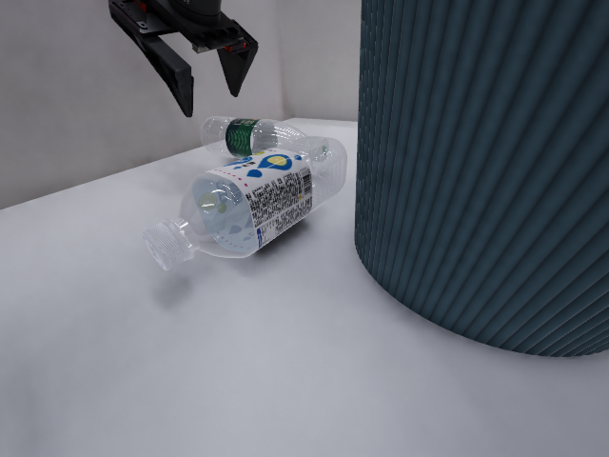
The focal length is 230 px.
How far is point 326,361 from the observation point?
4.69 inches

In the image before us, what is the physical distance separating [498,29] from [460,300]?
0.346ft

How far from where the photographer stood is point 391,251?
5.29 inches

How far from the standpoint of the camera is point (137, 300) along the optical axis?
15.0 centimetres

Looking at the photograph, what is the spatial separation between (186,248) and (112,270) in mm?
87

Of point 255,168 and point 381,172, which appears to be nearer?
point 381,172

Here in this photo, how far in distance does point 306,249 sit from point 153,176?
0.973ft

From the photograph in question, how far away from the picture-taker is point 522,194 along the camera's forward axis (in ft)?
0.263

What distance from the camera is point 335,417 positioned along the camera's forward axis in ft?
0.329

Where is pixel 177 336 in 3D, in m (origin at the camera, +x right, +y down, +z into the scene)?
(-0.076, 0.064, 0.129)

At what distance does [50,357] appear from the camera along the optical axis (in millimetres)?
118

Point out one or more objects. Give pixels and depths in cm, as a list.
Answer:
- clear plastic bottle (213, 214): 14.3 cm

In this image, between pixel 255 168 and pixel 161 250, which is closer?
pixel 161 250

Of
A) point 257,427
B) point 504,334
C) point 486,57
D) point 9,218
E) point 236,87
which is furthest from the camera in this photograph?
point 236,87

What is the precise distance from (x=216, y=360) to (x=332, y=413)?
63 millimetres

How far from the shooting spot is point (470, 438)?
96 mm

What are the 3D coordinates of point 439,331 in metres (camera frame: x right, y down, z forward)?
(0.075, 0.058, 0.133)

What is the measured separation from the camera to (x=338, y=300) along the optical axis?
15.0cm
